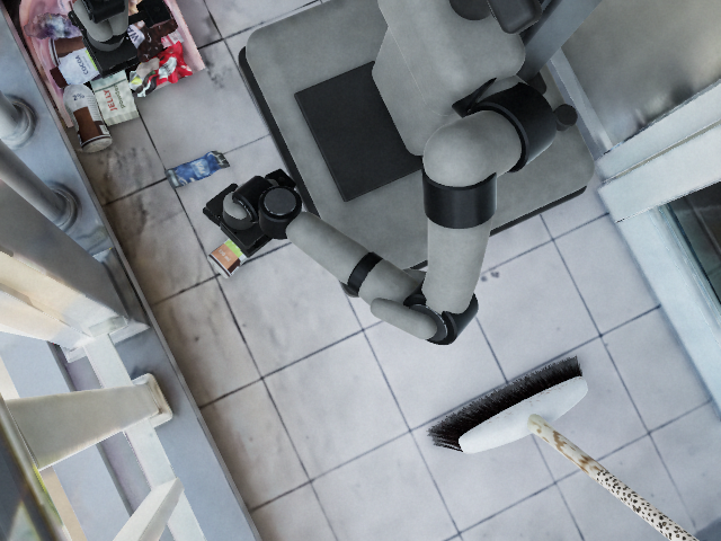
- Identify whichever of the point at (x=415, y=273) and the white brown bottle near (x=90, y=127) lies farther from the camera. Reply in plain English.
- Between the point at (x=415, y=273) and the white brown bottle near (x=90, y=127), the one lying at greater depth is the white brown bottle near (x=90, y=127).
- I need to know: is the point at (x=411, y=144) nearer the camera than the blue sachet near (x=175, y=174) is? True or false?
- True.
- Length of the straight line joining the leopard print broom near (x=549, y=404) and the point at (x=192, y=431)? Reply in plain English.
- The straight-line distance between the leopard print broom near (x=549, y=404) and the point at (x=192, y=431) is 0.6 metres.
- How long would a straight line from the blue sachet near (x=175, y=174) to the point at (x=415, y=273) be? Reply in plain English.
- The vector from the blue sachet near (x=175, y=174) to the point at (x=415, y=273) has a length of 0.6 metres.
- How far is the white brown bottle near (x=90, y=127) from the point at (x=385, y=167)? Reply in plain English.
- The real-world distance between the white brown bottle near (x=90, y=127) and the point at (x=385, y=167) is approximately 0.5 metres.
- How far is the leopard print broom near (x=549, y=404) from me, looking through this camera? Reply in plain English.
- The estimated depth of the leopard print broom near (x=549, y=404) from the camera is 1.5 metres.
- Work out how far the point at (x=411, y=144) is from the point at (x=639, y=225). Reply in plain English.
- A string stretched from the point at (x=411, y=144) to the point at (x=639, y=225) would measure 0.5 metres.
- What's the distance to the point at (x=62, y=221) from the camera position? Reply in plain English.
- The camera sees the point at (x=62, y=221) at a depth of 1.4 metres.
